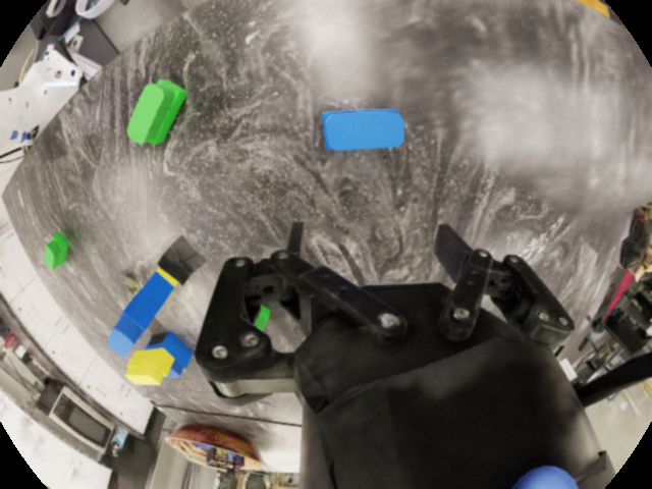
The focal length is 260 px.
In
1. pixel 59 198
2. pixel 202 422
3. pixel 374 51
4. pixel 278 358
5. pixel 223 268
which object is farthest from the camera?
pixel 202 422

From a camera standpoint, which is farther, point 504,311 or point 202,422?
point 202,422

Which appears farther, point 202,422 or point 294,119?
point 202,422

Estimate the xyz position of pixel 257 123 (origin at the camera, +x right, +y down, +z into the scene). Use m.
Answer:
(-0.067, -0.118, 0.224)

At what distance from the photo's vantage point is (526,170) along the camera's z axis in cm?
24.2

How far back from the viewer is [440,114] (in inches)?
8.59

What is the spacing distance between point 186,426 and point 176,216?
72.0 centimetres

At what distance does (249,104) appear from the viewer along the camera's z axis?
0.702 feet

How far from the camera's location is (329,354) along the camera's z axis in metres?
0.069

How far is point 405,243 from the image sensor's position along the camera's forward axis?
292 mm

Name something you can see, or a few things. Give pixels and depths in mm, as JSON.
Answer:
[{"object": "green block", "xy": [159, 116], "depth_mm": 186}, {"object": "black mesh basket", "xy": [209, 456], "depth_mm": 544}, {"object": "blue brick", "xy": [179, 349], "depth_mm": 376}, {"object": "brown wooden bowl", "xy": [246, 447], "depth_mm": 573}]

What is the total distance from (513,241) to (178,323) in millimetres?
533

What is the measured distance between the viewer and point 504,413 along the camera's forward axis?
1.03 inches

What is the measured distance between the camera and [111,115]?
201 millimetres

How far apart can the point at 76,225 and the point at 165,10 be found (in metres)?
0.409

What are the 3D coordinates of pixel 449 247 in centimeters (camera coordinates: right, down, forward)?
(7.3, 0.2, 13.9)

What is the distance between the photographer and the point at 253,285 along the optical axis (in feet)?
0.348

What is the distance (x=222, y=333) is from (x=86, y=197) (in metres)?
0.374
